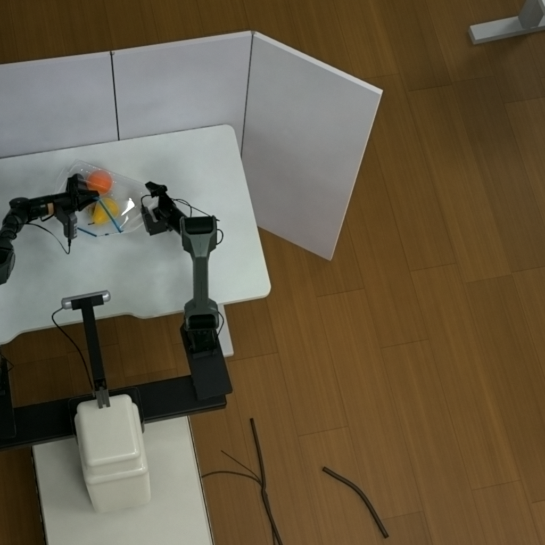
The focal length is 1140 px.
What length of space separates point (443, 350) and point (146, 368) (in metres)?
1.09

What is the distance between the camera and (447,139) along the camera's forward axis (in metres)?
4.55

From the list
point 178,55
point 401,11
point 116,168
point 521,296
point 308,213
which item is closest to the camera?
point 178,55

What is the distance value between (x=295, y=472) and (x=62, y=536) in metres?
0.96

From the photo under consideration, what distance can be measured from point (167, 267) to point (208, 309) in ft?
1.11

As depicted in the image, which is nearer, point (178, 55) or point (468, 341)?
point (178, 55)

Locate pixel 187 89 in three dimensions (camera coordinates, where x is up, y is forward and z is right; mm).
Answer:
(550, 3421, -257)

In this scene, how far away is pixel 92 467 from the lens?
112.70 inches

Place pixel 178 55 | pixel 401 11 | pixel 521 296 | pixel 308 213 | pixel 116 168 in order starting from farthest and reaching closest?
1. pixel 401 11
2. pixel 521 296
3. pixel 308 213
4. pixel 116 168
5. pixel 178 55

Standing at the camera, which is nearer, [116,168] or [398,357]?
[116,168]

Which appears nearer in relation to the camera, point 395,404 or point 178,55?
point 178,55

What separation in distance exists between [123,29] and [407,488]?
2.14m

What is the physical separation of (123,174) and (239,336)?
88.8cm

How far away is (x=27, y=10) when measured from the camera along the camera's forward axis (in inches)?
181.37

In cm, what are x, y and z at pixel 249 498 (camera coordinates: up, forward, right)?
(-78.5, 395.3, -7.9)

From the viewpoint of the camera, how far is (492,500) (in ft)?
13.20

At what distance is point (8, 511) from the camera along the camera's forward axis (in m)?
3.87

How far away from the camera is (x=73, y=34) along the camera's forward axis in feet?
15.04

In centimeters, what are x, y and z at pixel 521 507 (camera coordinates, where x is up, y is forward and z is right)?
(-83.1, 402.3, 88.2)

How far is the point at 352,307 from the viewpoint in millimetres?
4250

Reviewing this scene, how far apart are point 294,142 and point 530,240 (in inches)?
48.77

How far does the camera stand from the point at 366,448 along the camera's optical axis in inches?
159.59

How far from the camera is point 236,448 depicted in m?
4.01
